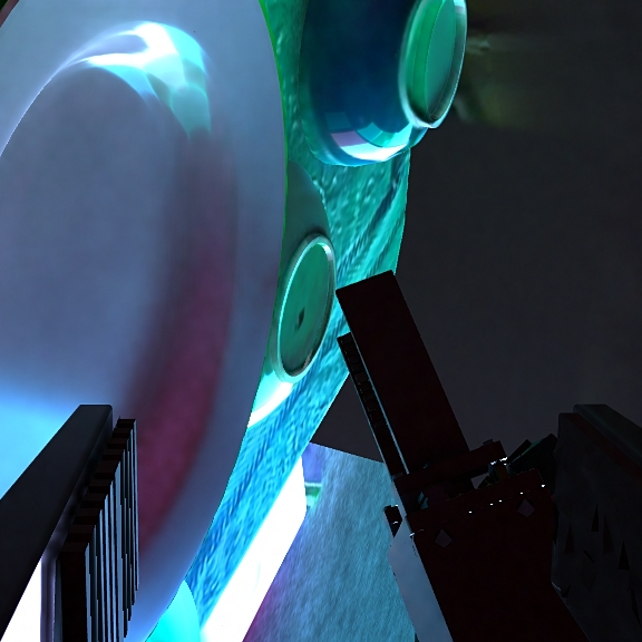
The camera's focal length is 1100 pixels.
Query: what in-plane offset gets the end effector aligned with point x=419, y=551 in the wrist cam view
Report lengths in centimetres.
Result: 4.1 to the right, then 8.3 down
Query: How much approach distance remains between the fingertips and point x=245, y=376 in centimetres?
Result: 28.4
Query: How far left or right should I steer the arm to line up with point x=245, y=376 in centimetres?
Result: 1.2 to the left
